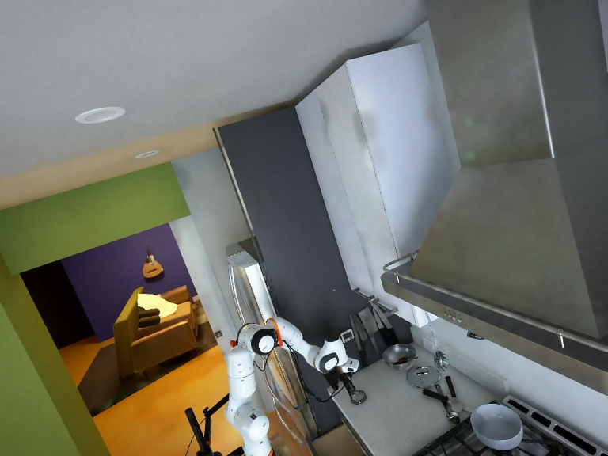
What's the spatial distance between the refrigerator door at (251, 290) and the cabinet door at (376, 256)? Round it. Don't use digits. seventy-one centimetres
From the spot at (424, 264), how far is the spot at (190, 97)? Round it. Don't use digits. one hundred one centimetres
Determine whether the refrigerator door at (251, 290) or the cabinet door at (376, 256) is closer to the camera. the cabinet door
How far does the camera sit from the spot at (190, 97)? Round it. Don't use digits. one hundred twenty-two centimetres
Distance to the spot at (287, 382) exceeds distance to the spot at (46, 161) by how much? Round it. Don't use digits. forty-six centimetres
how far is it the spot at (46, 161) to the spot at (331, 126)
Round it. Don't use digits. one hundred twenty-five centimetres
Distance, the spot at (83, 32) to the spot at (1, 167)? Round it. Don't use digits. one hundred eight centimetres
